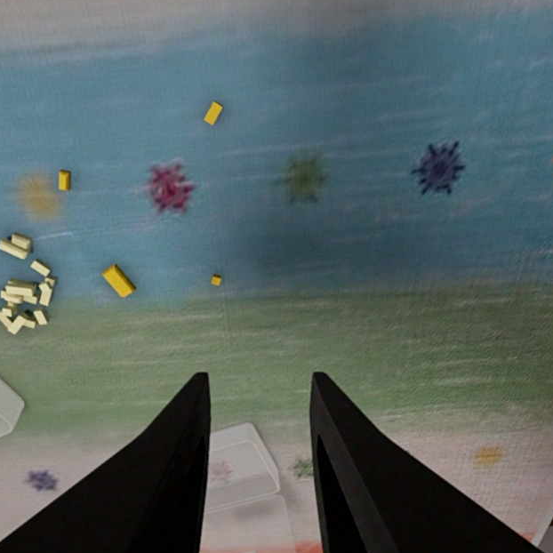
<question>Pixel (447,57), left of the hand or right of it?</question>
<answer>Right.</answer>
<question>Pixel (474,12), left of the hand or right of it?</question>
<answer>Right.</answer>
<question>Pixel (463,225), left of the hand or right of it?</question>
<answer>Right.</answer>
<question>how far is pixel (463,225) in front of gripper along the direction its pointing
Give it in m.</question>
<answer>Approximately 0.124 m.</answer>
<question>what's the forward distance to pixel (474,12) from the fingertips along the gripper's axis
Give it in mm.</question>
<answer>Approximately 124 mm.</answer>
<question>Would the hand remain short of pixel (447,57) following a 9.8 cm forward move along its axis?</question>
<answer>Yes.</answer>
